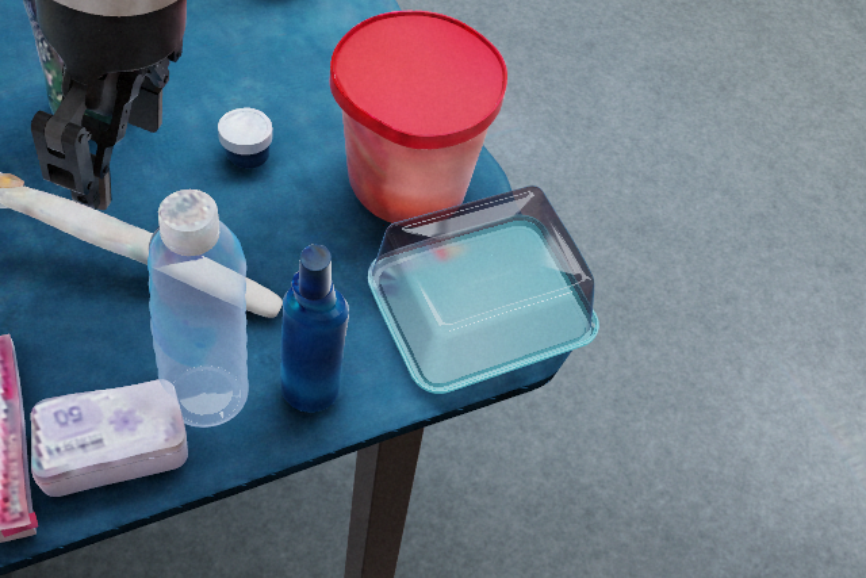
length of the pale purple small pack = 8.7 cm
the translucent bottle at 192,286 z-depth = 62.2 cm
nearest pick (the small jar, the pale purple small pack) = the pale purple small pack
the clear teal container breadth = 14.1 cm
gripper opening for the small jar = 3.7 cm
